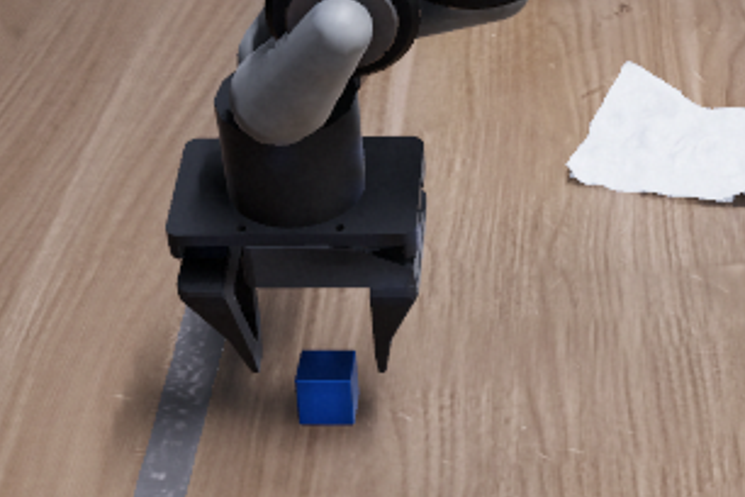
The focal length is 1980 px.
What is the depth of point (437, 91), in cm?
117.6
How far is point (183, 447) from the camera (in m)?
0.886
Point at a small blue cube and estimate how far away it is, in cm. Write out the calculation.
Position in the image: (329, 405)
Endpoints: (327, 350), (327, 426)
Size in pixels = 426 - 350 = 76 px
True size ≈ 3.4 cm
Distance from the camera = focal length * true size / size in pixels = 1980 * 3.4 / 76 = 88.6 cm
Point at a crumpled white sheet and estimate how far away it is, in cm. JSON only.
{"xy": [675, 152], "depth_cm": 110.0}
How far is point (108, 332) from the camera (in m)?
0.967
